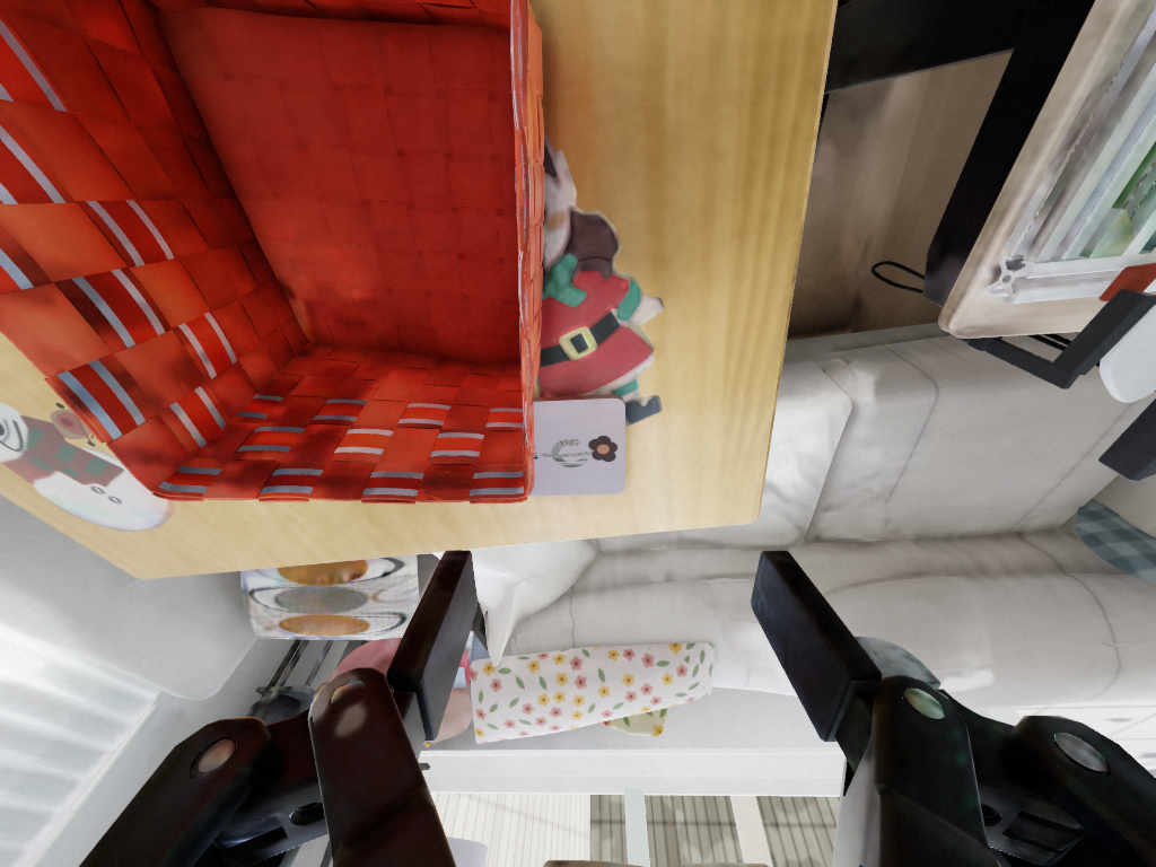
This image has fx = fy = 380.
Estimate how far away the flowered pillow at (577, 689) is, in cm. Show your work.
Actual size ≈ 69.8 cm
Edges: (471, 702), (713, 674)
Size in pixels = √((713 − 471)² + (702 − 674)²) = 244 px
Depth = focal length × actual size ÷ size in pixels = 380 × 69.8 ÷ 244 = 108.7 cm
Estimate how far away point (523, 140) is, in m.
0.06
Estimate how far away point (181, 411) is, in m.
0.13
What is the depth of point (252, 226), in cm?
14.9
